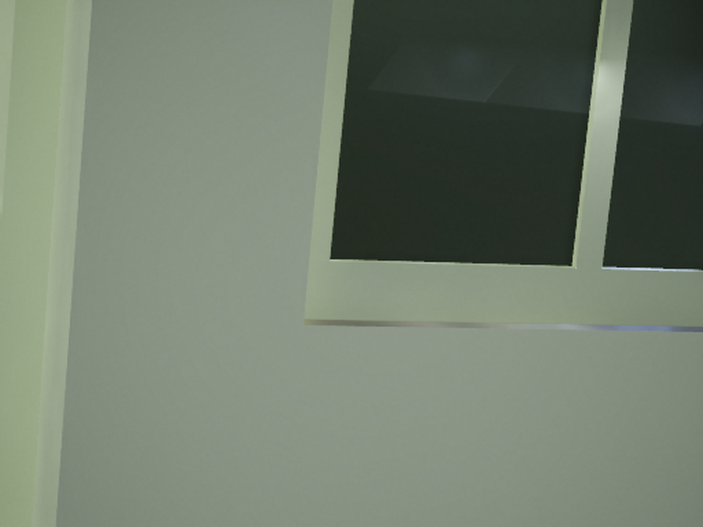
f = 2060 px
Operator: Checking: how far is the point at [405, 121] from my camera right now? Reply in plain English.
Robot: The camera sees the point at [405, 121] at a depth of 4.10 m.
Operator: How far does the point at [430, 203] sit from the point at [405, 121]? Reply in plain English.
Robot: The point at [430, 203] lies at a distance from the point at [405, 121] of about 0.18 m.
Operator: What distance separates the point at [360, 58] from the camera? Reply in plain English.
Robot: The camera is separated from the point at [360, 58] by 4.05 m.
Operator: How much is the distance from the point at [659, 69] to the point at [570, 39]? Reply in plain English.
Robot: As the crow flies, the point at [659, 69] to the point at [570, 39] is 0.22 m.
